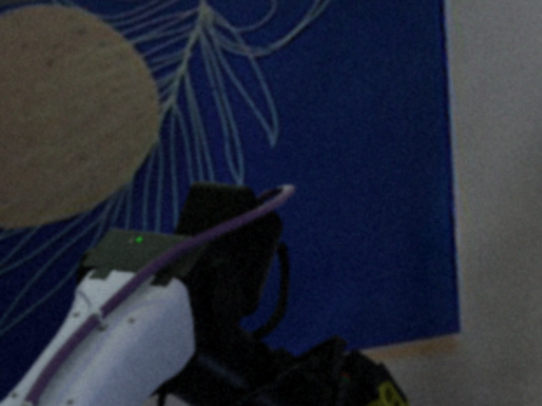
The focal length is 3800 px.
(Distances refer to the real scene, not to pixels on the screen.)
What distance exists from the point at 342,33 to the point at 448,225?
0.598 ft

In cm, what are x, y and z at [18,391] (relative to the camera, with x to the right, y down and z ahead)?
(-13.8, 10.3, 207.9)

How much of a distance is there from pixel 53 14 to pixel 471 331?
42.7cm

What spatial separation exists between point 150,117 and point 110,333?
64.9cm

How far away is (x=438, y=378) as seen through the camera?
2.901m

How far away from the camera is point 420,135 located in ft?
9.237

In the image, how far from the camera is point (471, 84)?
2809mm

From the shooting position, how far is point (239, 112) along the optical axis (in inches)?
109.12

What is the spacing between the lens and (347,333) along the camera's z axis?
2866mm

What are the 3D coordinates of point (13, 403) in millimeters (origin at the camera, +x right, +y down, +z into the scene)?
(-140, 109, 2068)

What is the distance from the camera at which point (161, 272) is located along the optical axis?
85.43 inches

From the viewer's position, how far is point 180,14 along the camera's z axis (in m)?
2.730

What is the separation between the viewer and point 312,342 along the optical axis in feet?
9.388

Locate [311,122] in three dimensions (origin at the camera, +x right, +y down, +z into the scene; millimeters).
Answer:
(29, -59, 2789)

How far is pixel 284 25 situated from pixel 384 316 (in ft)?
0.834

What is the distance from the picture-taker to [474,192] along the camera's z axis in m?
2.845

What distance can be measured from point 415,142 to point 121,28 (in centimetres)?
24.7
